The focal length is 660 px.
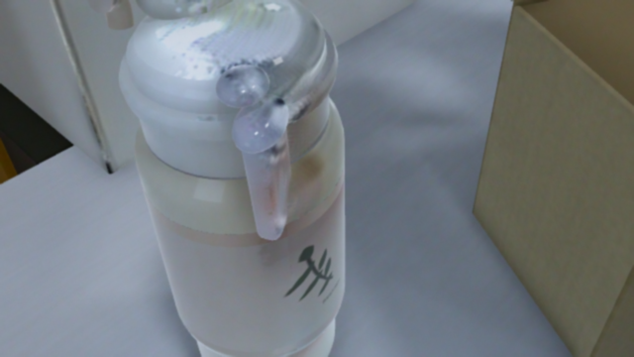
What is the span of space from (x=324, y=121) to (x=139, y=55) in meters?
0.060

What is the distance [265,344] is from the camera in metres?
0.248

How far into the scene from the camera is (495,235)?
33.9 cm

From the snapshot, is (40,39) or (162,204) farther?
(40,39)

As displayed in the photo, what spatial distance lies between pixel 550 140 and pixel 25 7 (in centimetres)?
27.0

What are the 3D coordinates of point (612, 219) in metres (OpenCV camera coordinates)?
(0.110, 0.015, 0.244)

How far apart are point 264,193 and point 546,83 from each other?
13.9 cm

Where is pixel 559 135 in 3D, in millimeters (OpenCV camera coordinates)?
(97, -17, 264)

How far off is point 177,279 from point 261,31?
10.0 centimetres

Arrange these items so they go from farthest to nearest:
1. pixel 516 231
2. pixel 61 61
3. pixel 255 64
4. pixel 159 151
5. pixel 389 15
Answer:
pixel 389 15 > pixel 61 61 > pixel 516 231 > pixel 159 151 > pixel 255 64

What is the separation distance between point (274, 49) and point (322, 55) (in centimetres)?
1.8

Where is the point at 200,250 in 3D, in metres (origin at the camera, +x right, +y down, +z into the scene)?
(-0.038, 0.024, 0.216)

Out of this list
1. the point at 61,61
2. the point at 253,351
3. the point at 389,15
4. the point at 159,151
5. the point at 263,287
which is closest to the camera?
the point at 159,151

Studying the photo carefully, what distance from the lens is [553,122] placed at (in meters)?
0.265

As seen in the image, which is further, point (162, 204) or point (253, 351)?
point (253, 351)

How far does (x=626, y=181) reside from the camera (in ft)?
0.759

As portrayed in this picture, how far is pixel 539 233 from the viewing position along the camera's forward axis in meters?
0.296

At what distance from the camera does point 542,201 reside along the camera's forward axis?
0.944ft

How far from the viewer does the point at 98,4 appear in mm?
187

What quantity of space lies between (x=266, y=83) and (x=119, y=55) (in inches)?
8.20

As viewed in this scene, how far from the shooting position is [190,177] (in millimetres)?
200

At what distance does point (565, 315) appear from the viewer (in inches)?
11.50

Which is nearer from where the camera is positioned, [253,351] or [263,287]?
[263,287]
